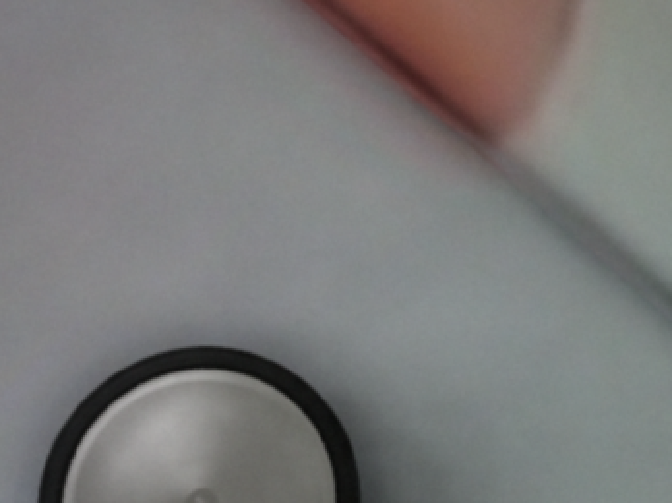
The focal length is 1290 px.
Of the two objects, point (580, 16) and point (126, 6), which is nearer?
point (580, 16)

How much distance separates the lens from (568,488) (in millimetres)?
159

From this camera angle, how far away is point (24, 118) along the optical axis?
180 millimetres

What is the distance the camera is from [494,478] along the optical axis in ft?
0.524

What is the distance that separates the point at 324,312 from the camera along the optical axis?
0.553 ft

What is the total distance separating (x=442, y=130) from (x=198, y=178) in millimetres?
35

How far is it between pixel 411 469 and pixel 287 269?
3.1 cm

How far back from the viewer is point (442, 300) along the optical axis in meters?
0.169

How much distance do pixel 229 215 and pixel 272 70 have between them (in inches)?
0.93

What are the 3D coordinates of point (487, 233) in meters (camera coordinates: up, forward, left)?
(0.002, 0.173, -0.020)

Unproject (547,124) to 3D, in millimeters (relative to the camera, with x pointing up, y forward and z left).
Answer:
(16, 163, -27)

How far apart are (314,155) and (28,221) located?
0.040 metres

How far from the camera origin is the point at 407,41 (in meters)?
0.177

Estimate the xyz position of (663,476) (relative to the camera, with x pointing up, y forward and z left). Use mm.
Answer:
(-28, 160, -41)

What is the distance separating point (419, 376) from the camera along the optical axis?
165 millimetres

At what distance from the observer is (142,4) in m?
0.188

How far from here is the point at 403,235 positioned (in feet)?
0.568

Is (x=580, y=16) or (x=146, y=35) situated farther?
(x=146, y=35)
